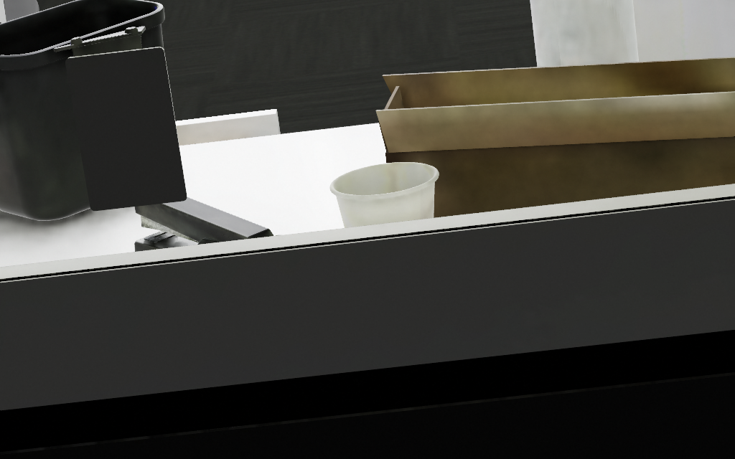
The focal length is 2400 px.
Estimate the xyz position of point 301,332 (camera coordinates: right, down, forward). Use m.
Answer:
(-0.049, 0.077, 1.791)

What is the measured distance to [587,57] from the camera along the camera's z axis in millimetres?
2109

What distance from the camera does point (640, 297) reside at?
1.78 m

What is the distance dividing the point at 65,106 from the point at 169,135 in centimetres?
46.9

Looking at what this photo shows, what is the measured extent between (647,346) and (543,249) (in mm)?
111

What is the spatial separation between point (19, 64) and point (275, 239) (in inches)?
18.12

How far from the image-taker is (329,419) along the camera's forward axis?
5.953 feet

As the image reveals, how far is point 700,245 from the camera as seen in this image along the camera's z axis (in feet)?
5.79

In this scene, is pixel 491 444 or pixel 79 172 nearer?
pixel 491 444

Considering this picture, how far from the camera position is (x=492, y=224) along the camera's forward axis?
1764mm

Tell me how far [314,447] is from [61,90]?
0.52m

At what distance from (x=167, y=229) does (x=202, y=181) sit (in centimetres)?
21.8

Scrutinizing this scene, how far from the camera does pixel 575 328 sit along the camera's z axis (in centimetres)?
178.7

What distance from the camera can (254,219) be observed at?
216.2 cm

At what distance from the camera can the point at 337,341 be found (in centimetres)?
179.3

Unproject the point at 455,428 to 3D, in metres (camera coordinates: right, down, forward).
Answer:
(0.066, 0.150, 1.815)

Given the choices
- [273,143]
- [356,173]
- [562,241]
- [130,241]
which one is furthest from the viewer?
[273,143]

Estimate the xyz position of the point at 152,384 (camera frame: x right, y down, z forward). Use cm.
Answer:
(-16.2, 11.7, 180.6)

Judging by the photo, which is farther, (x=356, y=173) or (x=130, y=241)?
(x=130, y=241)

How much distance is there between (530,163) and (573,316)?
19.6cm

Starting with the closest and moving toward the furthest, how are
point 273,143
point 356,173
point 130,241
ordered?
point 356,173 → point 130,241 → point 273,143

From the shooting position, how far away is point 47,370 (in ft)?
5.92
